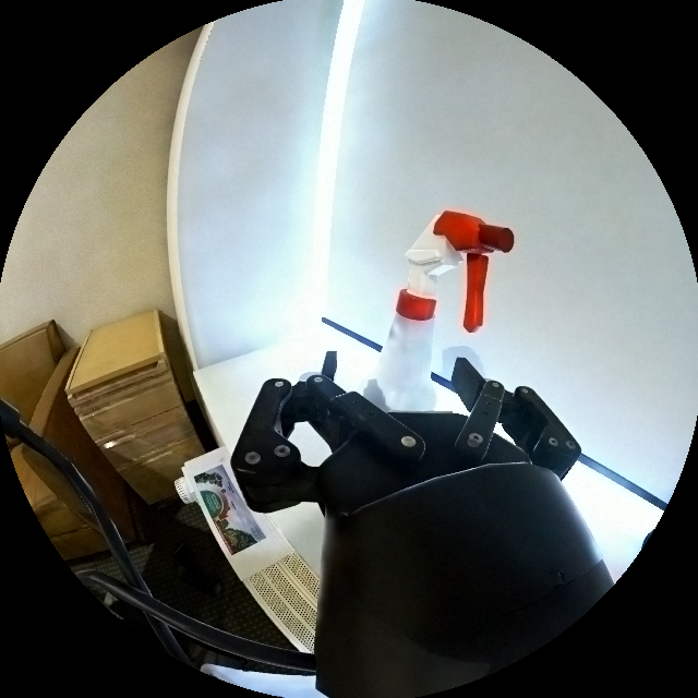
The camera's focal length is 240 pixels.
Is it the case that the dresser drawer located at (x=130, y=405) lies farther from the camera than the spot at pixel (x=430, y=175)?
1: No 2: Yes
2
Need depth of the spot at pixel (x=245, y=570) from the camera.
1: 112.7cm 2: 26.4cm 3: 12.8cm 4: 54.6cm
2
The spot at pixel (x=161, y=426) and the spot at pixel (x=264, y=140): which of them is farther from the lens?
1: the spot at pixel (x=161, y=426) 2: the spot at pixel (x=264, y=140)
1
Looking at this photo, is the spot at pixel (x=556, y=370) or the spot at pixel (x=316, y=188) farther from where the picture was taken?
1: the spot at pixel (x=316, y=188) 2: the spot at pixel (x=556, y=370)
1
